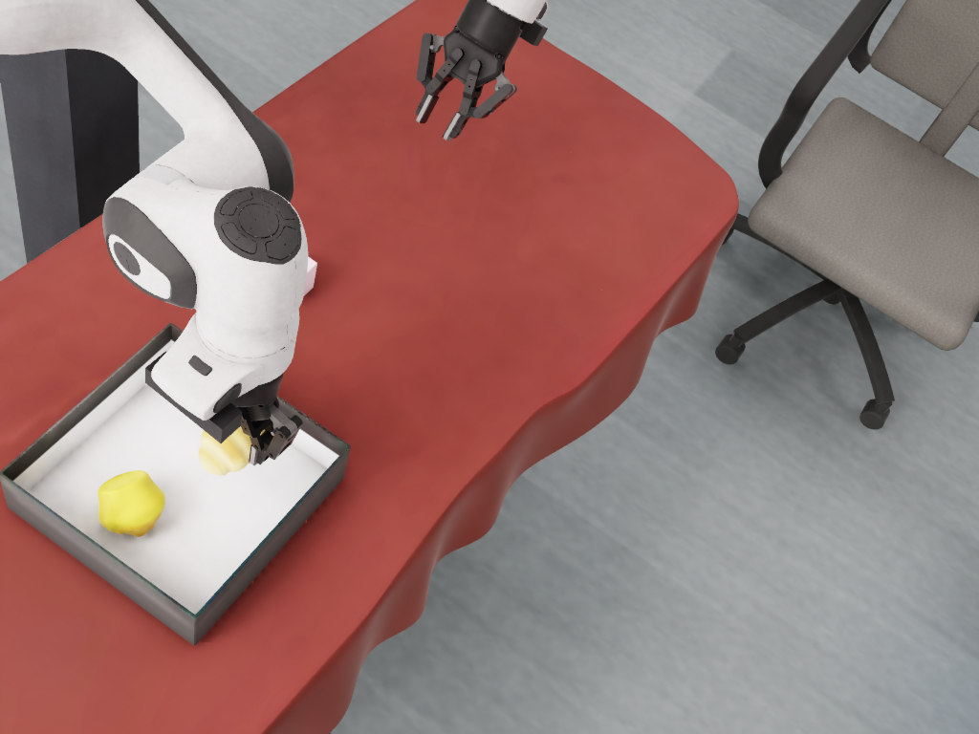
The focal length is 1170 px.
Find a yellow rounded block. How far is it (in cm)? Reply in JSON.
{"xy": [137, 510], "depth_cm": 119.4}
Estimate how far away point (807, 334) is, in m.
2.660
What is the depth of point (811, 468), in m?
2.451
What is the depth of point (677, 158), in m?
1.762
